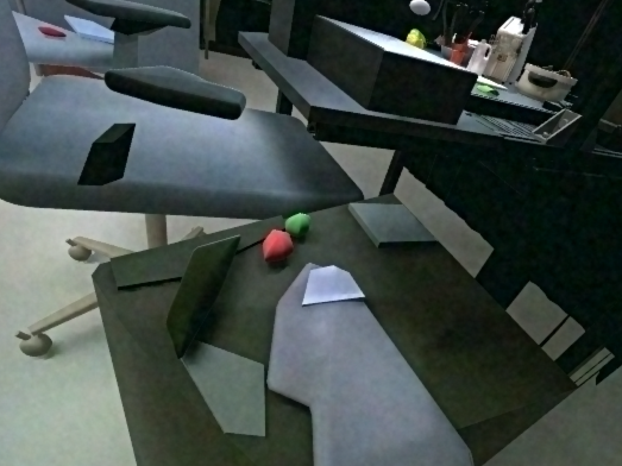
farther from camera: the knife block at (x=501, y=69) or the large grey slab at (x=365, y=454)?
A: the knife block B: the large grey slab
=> A
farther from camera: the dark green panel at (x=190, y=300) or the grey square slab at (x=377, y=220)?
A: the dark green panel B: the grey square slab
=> B
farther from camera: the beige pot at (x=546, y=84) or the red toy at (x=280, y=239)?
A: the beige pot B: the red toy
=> A
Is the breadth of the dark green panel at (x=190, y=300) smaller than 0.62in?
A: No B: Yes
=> A
